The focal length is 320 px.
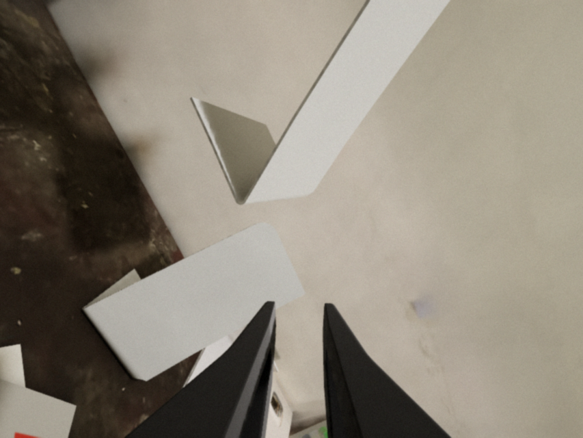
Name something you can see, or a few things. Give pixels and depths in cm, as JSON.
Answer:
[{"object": "white bent stand", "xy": [155, 308], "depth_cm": 32.8}]

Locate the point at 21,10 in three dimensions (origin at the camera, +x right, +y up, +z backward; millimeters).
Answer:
(-319, 245, -374)

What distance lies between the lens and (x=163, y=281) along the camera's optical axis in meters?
0.33

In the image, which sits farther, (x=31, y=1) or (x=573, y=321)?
(x=573, y=321)

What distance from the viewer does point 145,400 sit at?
0.35m

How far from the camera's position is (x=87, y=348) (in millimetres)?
306

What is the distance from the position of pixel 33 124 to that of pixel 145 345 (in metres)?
0.26

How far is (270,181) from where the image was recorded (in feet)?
0.71

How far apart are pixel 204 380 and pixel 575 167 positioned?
0.53m

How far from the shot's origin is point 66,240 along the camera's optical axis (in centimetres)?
32.5

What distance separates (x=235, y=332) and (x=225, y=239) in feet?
0.81

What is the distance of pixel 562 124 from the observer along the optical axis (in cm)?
39.5

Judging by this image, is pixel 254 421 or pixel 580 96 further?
pixel 580 96

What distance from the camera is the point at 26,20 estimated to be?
14.79 inches

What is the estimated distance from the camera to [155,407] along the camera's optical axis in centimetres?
35.6

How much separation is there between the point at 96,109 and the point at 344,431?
1.628ft

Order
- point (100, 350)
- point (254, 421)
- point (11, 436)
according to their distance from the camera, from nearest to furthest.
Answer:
point (254, 421) → point (11, 436) → point (100, 350)

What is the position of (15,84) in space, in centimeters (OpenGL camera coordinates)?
(-29.0, 14.1, -33.3)
